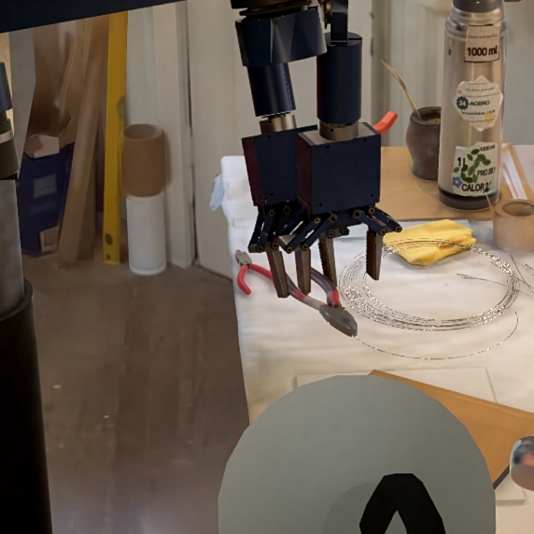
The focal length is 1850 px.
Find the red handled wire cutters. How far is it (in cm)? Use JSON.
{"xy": [241, 259], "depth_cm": 236.4}
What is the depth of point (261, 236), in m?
2.113
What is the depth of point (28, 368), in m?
2.145
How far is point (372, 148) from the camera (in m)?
1.984
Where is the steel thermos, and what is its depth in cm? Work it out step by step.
Location: (467, 65)
Edge pixels: (441, 99), (504, 102)
Size in pixels = √((504 − 441)² + (102 − 99)²) = 63 px
Real size ≈ 8.2 cm
Distance = focal length × real size / size in pixels = 1850 × 8.2 / 63 = 240.8 cm
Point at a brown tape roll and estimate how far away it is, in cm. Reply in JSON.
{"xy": [506, 230], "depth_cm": 236.8}
